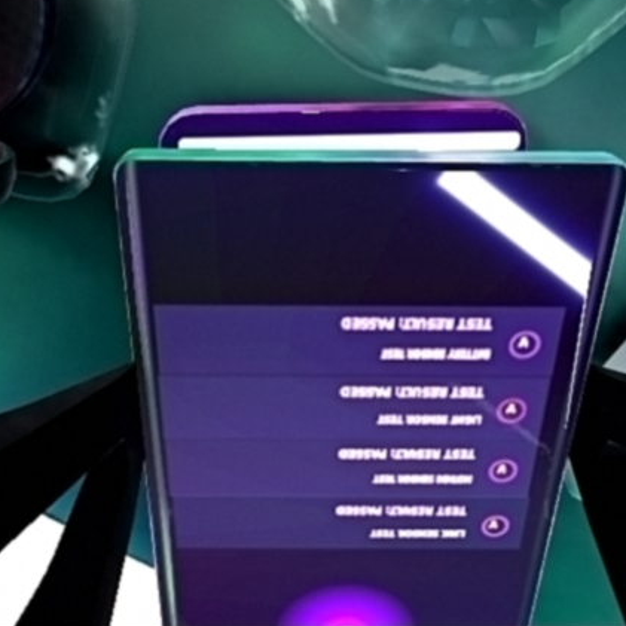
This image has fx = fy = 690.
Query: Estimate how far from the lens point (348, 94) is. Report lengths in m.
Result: 0.162
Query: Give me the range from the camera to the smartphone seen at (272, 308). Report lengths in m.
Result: 0.105
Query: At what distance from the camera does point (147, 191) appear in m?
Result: 0.096
